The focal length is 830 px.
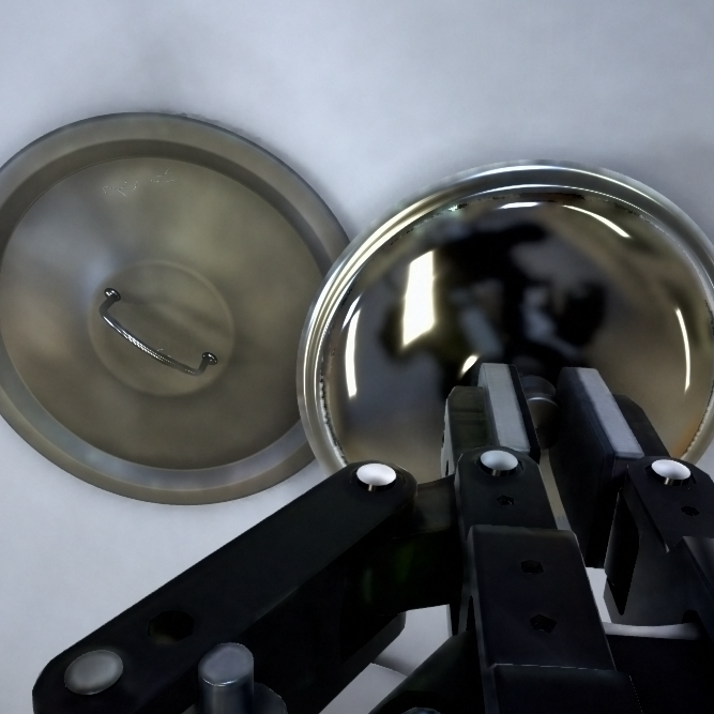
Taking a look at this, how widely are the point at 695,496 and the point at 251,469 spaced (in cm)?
12.4

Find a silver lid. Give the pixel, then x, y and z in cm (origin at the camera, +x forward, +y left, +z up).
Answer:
(97,336), at (20.0, 6.2, 0.5)

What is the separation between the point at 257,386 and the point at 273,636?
0.114 metres

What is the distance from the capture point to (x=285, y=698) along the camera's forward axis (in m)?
0.102

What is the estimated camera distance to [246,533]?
4.10 inches

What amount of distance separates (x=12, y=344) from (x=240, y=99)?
0.275ft

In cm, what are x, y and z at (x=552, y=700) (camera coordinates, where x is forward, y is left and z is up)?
(7.1, -1.7, -3.0)

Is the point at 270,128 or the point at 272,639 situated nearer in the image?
the point at 272,639

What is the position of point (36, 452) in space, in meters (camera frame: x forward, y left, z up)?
(0.219, 0.085, -0.025)

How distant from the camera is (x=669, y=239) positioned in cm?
16.0

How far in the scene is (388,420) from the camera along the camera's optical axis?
0.170 meters

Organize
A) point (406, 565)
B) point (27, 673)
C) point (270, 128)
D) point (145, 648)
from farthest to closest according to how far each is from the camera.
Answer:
point (27, 673) > point (270, 128) > point (406, 565) > point (145, 648)

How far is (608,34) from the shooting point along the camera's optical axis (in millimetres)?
170

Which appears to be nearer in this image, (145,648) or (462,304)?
(145,648)

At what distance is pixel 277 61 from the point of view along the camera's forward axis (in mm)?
176

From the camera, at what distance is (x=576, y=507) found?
14.4 centimetres

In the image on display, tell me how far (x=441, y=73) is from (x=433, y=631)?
15.1 centimetres

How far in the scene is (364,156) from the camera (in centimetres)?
18.3
